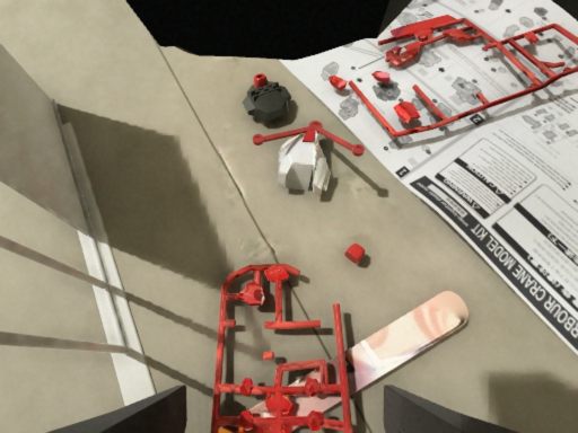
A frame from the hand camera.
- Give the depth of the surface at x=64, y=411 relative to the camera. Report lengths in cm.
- From where the picture was taken, the surface at x=64, y=411 is about 12cm away.
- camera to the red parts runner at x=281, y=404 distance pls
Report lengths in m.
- The camera is separated from the red parts runner at x=281, y=404 by 0.11m.
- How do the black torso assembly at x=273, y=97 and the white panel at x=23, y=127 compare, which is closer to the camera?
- The nearer to the camera, of the black torso assembly at x=273, y=97 and the white panel at x=23, y=127, is the white panel.
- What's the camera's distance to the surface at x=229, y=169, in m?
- Measured from the camera, the surface at x=229, y=169 is 0.17m away.
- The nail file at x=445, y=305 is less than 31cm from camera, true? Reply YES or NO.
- YES
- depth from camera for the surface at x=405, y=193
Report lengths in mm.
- The range from the camera to the surface at x=405, y=193 is 159mm.
